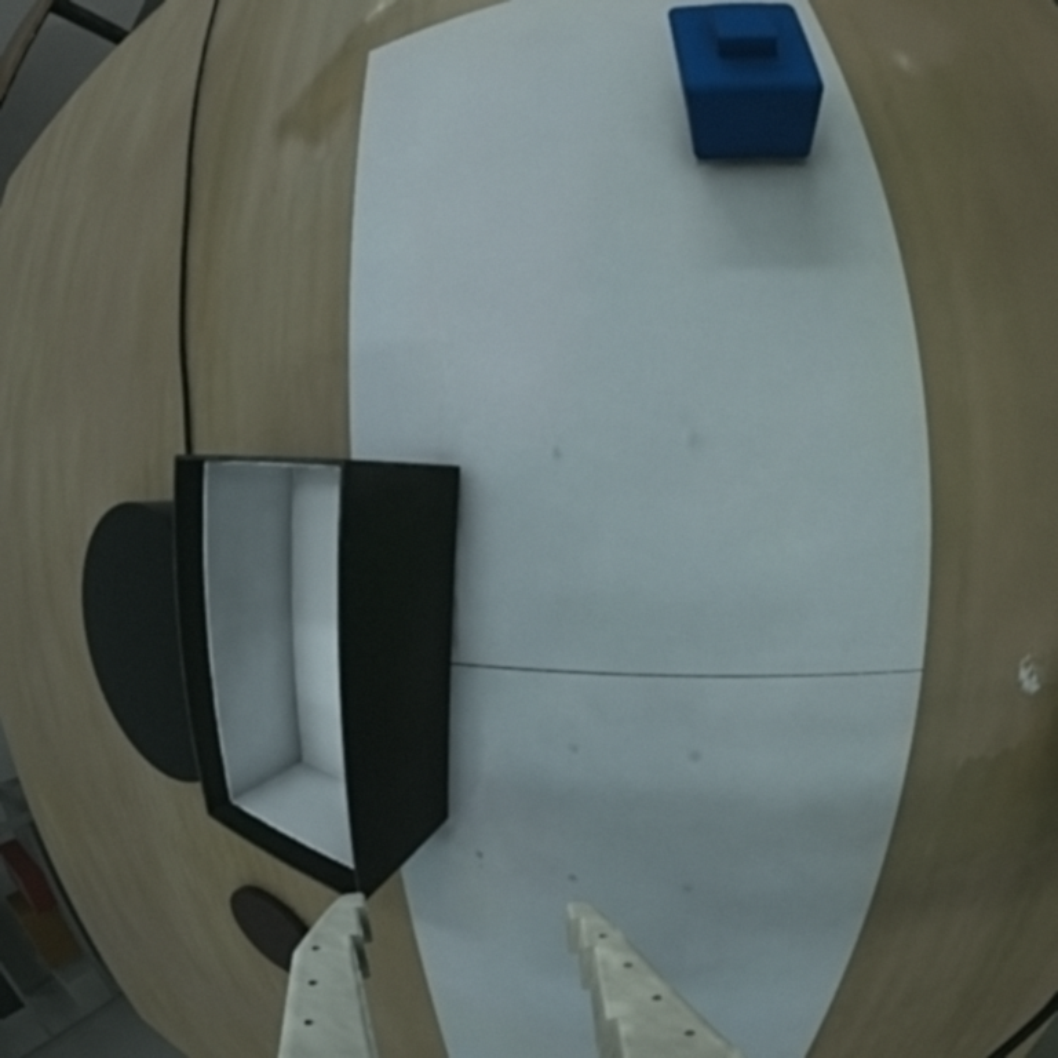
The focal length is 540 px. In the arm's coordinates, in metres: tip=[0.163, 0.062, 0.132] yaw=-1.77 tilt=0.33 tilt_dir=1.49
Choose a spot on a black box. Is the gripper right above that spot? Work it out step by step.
Black box: pixel (354, 681)
Spot straight below the gripper: (588, 744)
Error right in the picture ≈ -0.054 m
Error up in the picture ≈ 0.039 m
Picture right, in the arm's axes = (cos(yaw), sin(yaw)) = (cos(-1.77), sin(-1.77)) = (-0.198, -0.980)
Picture up, in the arm's axes = (-sin(yaw), cos(yaw)) = (0.980, -0.198)
Move = error right × picture right + error up × picture up = -0.054 × (-0.198, -0.980) + 0.039 × (0.980, -0.198) = (0.049, 0.045) m
New position = tip + move = (0.163, 0.062) + (0.049, 0.045) = (0.212, 0.107) m
Distance to move = √(0.049² + 0.045²) = 0.067 m
Lined up (within 0.02 m)? 0.067 ≥ 0.02, so no
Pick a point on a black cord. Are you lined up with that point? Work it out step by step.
Black cord: pixel (183, 323)
Spot straight below the gripper: (588, 744)
Error right in the picture ≈ -0.224 m
Error up in the picture ≈ 0.187 m
Picture right, in the arm's axes = (cos(yaw), sin(yaw)) = (cos(-1.77), sin(-1.77)) = (-0.198, -0.980)
Picture up, in the arm's axes = (-sin(yaw), cos(yaw)) = (0.980, -0.198)
Move = error right × picture right + error up × picture up = -0.224 × (-0.198, -0.980) + 0.187 × (0.980, -0.198) = (0.228, 0.182) m
New position = tip + move = (0.163, 0.062) + (0.228, 0.182) = (0.391, 0.244) m
Distance to move = √(0.228² + 0.182²) = 0.292 m
Lined up (within 0.02 m)? 0.292 ≥ 0.02, so no
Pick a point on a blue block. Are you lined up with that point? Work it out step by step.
Blue block: pixel (768, 86)
Spot straight below the gripper: (588, 744)
Error right in the picture ≈ 0.064 m
Error up in the picture ≈ 0.209 m
Picture right, in the arm's axes = (cos(yaw), sin(yaw)) = (cos(-1.77), sin(-1.77)) = (-0.198, -0.980)
Picture up, in the arm's axes = (-sin(yaw), cos(yaw)) = (0.980, -0.198)
Move = error right × picture right + error up × picture up = 0.064 × (-0.198, -0.980) + 0.209 × (0.980, -0.198) = (0.192, -0.104) m
New position = tip + move = (0.163, 0.062) + (0.192, -0.104) = (0.355, -0.042) m
Distance to move = √(0.192² + (-0.104)²) = 0.218 m
Lined up (within 0.02 m)? 0.218 ≥ 0.02, so no
